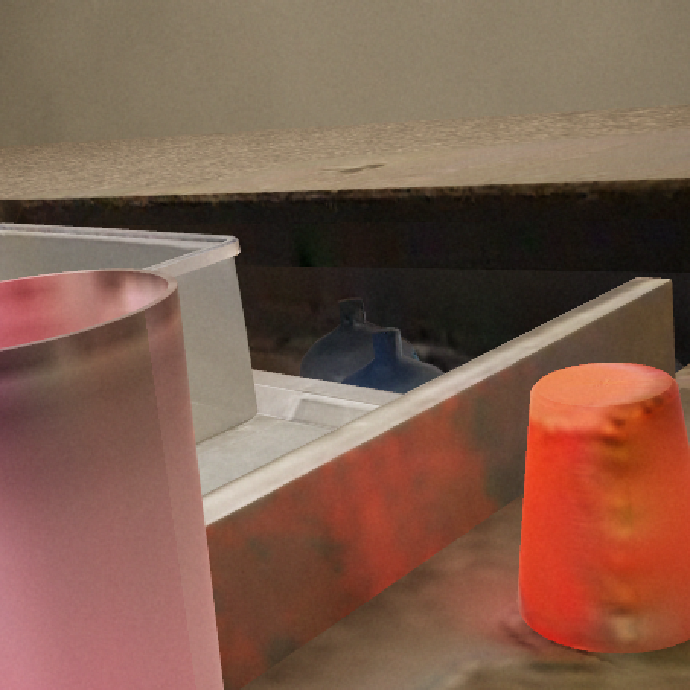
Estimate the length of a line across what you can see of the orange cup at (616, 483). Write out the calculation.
True span ≈ 10.0 cm
Edges: (616, 362), (616, 653)
Span in pixels = 653 − 362 = 291 px
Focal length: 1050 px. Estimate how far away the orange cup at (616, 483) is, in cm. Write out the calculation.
Depth = focal length × true span / span in pixels = 1050 × 10.0 / 291 = 36.1 cm
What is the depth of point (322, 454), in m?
0.390
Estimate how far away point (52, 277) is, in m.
0.254
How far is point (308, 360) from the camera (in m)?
2.278
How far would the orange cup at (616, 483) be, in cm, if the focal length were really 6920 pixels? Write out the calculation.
Depth = focal length × true span / span in pixels = 6920 × 10.0 / 291 = 237.8 cm
